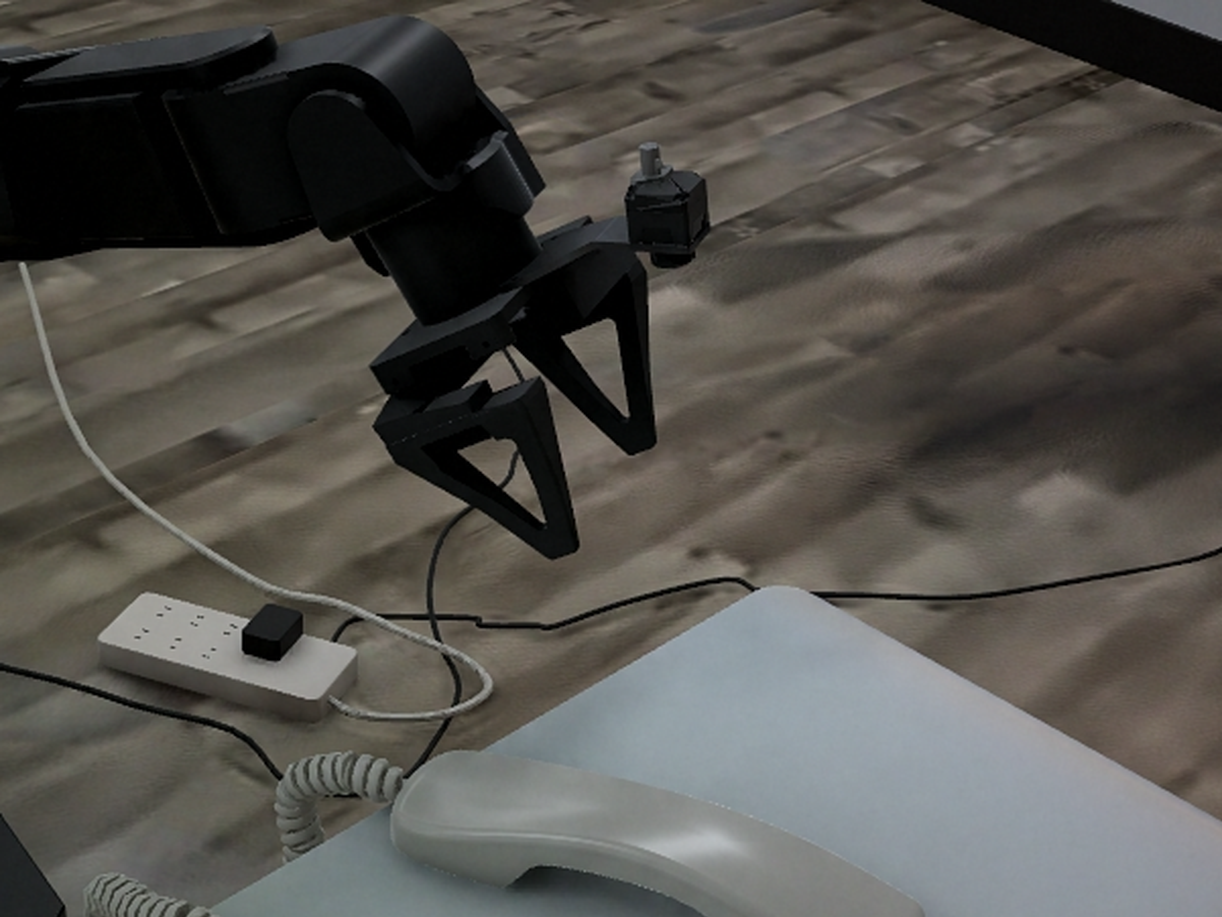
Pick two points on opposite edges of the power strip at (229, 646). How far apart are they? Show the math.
Physical size: about 23.4 cm
Edge pixels: (120, 615), (353, 681)
Apparent size = sqrt((353 - 120)^2 + (681 - 615)^2) = 242 px
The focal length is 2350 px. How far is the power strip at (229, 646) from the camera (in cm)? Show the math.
Distance = focal length * physical size / apparent size = 2350 * 23.4 / 242 = 227.2 cm
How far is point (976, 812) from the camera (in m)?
0.949
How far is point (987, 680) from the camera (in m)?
2.334
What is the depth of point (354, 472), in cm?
254.5
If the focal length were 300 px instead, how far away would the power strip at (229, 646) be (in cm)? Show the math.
Distance = focal length * physical size / apparent size = 300 * 23.4 / 242 = 29.0 cm
